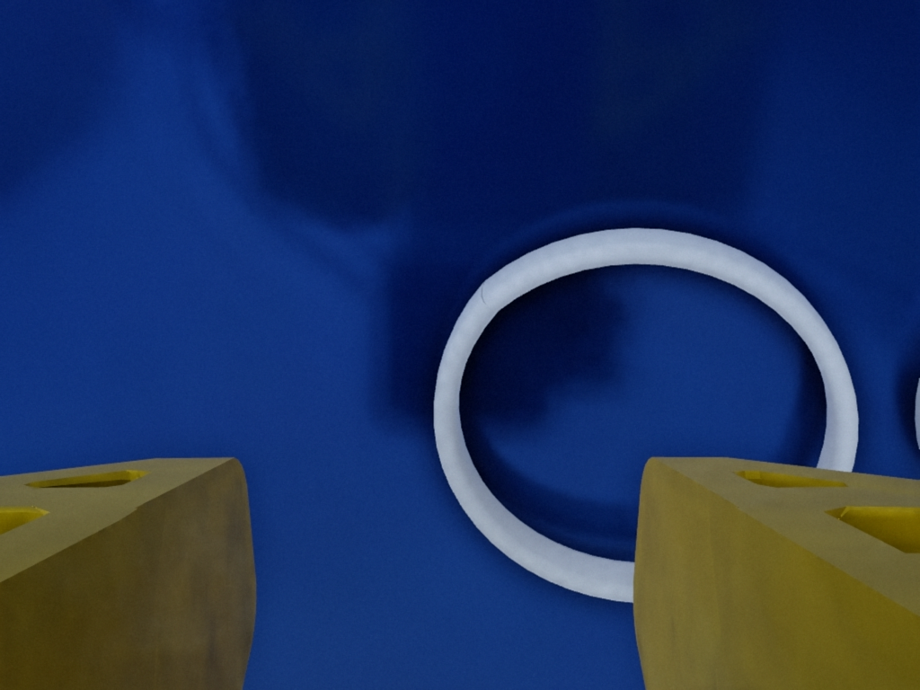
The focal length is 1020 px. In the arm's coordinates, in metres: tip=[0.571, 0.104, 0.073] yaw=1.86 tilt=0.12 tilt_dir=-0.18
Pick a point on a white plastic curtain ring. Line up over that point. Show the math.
White plastic curtain ring: pixel (542, 559)
Where the gripper would land: (464, 340)
Offset right in the picture ≈ 0.008 m
Offset up in the picture ≈ -0.028 m
Picture right, in the arm's axes = (cos(yaw), sin(yaw)) = (cos(1.86), sin(1.86)) = (-0.285, 0.958)
Picture up, in the arm's axes = (-sin(yaw), cos(yaw)) = (-0.958, -0.285)
Move = offset right · picture right + offset up · picture up = 0.008 · (-0.285, 0.958) + (-0.028) · (-0.958, -0.285) = (0.025, 0.016) m
New position = tip + move = (0.571, 0.104) + (0.025, 0.016) = (0.596, 0.120) m
Distance to move = √(0.025² + 0.016²) = 0.030 m
Lined up already (within 0.02 m)? 0.030 ≥ 0.02, so no
